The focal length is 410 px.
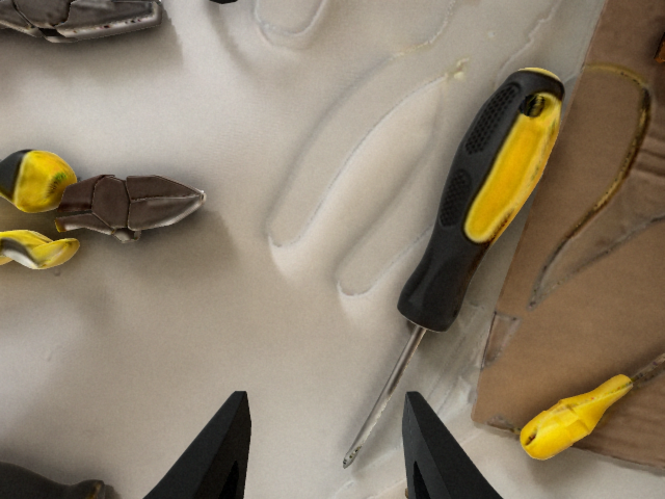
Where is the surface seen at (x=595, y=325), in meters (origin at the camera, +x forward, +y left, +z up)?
(0.168, -0.107, -0.031)

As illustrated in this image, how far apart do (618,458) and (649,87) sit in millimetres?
152

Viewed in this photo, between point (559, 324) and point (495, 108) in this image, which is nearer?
point (495, 108)

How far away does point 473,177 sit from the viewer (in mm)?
138

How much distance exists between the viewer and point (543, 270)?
0.541 ft

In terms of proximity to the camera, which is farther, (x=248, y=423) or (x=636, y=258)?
(x=636, y=258)

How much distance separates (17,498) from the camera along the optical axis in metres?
0.159

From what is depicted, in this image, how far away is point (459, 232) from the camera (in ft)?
0.468

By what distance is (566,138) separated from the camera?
15.7cm

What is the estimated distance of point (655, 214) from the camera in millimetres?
162

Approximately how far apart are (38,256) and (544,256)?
191 mm

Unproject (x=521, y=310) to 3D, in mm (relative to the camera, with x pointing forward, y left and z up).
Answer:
(167, -76, -25)

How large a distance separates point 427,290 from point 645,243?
93mm

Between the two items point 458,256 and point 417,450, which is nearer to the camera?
point 417,450

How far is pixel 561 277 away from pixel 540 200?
32mm

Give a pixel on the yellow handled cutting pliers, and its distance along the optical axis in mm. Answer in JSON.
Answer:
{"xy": [46, 179], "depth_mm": 145}

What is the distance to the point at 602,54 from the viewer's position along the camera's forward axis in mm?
153

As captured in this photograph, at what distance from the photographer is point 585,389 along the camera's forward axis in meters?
0.172
